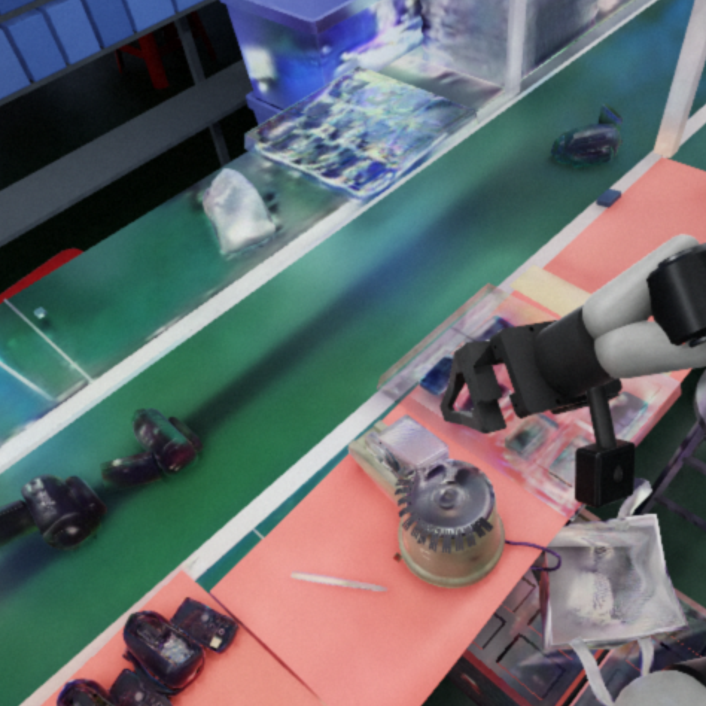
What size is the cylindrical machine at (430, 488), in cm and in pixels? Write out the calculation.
Real span ≈ 23.3 cm
Edge pixels: (396, 420), (478, 582)
Span in pixels = √((478 - 396)² + (582 - 420)²) = 182 px
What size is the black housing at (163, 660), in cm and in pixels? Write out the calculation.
Real span ≈ 10.9 cm
Edge pixels: (123, 629), (191, 682)
Span in pixels = √((191 - 123)² + (682 - 629)²) = 86 px
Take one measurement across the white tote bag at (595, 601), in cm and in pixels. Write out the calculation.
Real span ≈ 20.1 cm
Edge pixels: (540, 616), (671, 581)
Span in pixels = √((671 - 540)² + (616 - 581)²) = 136 px
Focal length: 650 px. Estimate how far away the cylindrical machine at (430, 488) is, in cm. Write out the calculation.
Depth = focal length × real span / span in pixels = 650 × 23.3 / 182 = 83.2 cm
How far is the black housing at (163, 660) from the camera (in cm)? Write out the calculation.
Depth = focal length × real span / span in pixels = 650 × 10.9 / 86 = 82.4 cm
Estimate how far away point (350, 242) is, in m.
1.304
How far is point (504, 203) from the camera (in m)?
1.330
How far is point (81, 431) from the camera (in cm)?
108.5
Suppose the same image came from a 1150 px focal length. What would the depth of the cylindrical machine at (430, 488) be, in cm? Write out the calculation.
Depth = focal length × real span / span in pixels = 1150 × 23.3 / 182 = 147.2 cm
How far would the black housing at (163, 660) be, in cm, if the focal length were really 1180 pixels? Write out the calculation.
Depth = focal length × real span / span in pixels = 1180 × 10.9 / 86 = 149.6 cm
